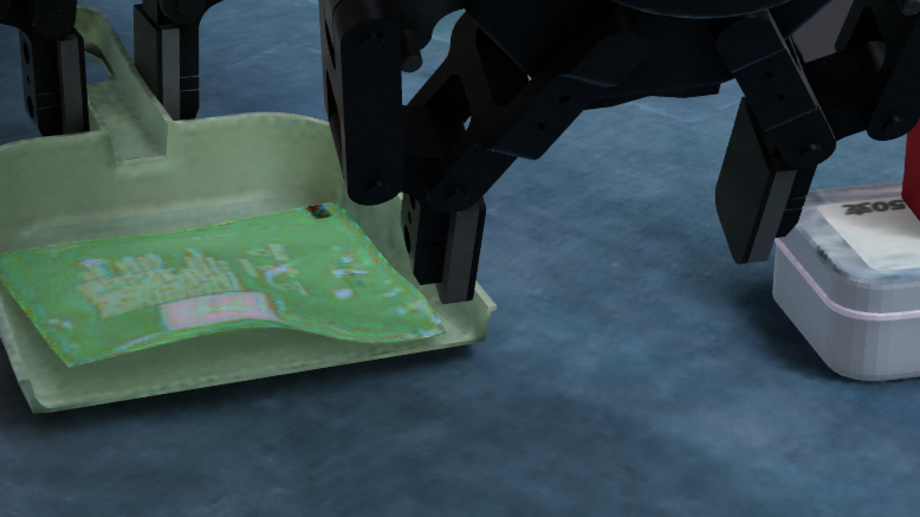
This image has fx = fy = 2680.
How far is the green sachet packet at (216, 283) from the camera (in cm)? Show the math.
Physical size ~ 10.0 cm
Opposite edges: (14, 299), (396, 269)
Size in pixels = sqrt((396 - 14)**2 + (299 - 269)**2) = 383 px
Distance from the camera = focal length * physical size / size in pixels = 2680 * 10.0 / 383 = 70.0 cm
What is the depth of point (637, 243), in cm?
76.4
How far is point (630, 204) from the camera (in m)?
0.791
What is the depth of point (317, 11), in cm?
95.0
